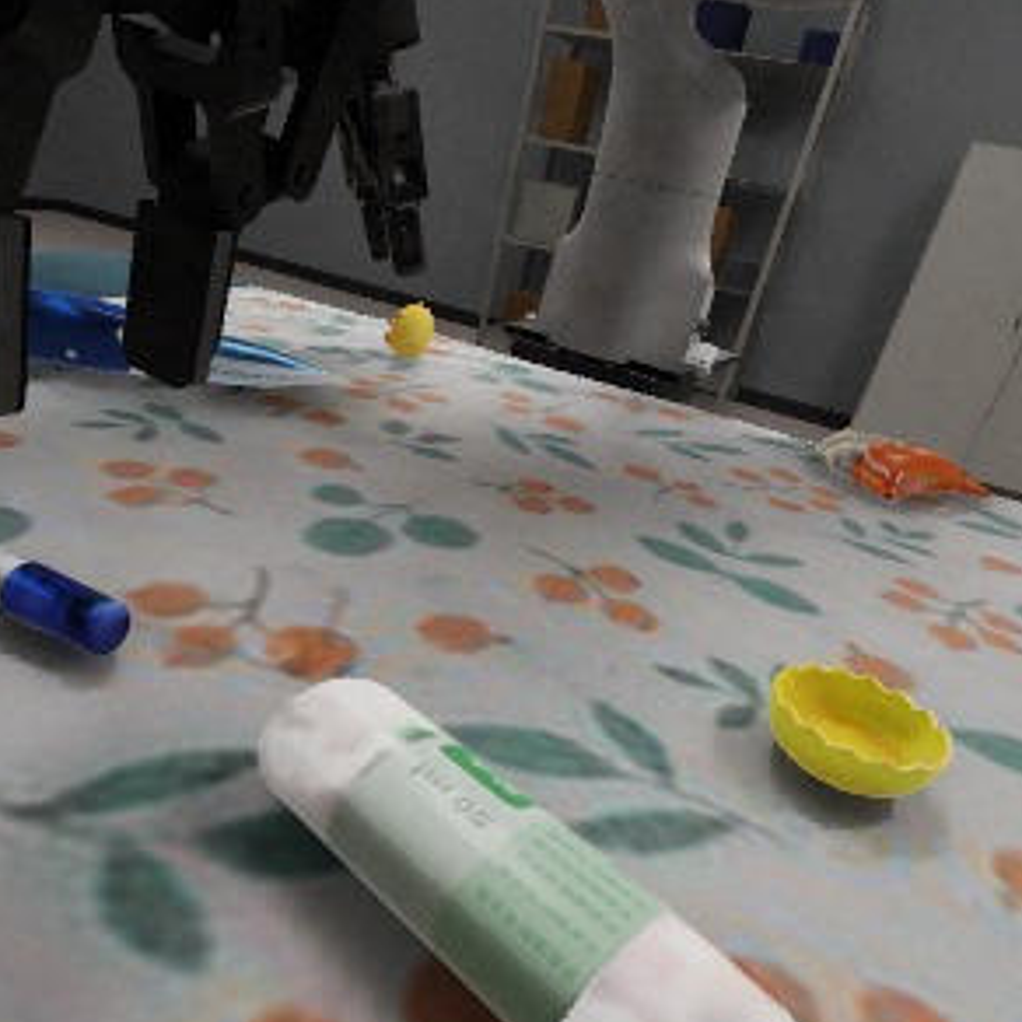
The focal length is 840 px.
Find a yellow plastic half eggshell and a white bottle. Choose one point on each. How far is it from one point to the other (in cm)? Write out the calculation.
Yellow plastic half eggshell: pixel (908, 747), depth ≈ 24.1 cm
White bottle: pixel (383, 761), depth ≈ 16.4 cm
Difference in the image plane ≈ 14.7 cm
Depth difference = 24.1 − 16.4 = 7.7 cm
Straight-line distance = √(difference in the image plane² + depth difference²) = √(14.7² + 7.7²) = 16.6 cm
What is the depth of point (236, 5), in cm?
15.2
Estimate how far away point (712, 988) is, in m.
0.13
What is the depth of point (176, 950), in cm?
15.1
